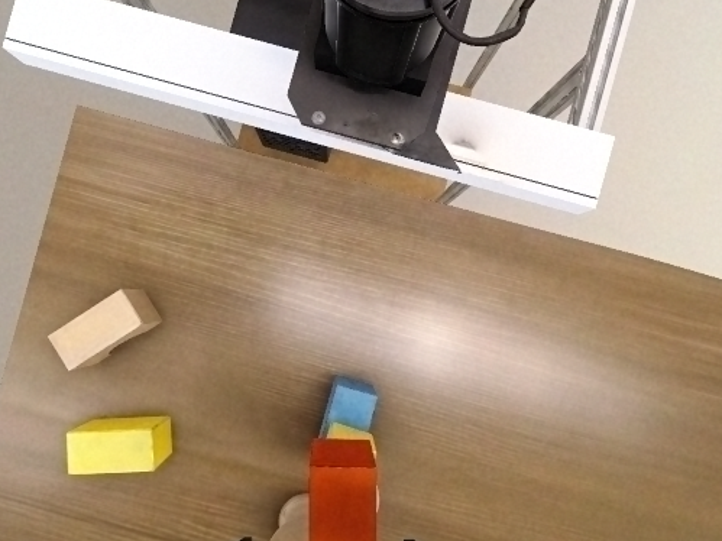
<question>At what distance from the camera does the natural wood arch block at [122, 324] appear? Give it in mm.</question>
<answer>Approximately 242 mm.</answer>
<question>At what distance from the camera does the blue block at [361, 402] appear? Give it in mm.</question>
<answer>Approximately 239 mm.</answer>
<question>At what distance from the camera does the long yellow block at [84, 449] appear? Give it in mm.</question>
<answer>Approximately 243 mm.</answer>
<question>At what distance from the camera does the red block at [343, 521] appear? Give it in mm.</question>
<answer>Approximately 150 mm.</answer>
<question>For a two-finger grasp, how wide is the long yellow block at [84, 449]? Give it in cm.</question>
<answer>About 3.9 cm across.</answer>
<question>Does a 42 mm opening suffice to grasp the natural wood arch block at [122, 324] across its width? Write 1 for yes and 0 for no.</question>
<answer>1</answer>
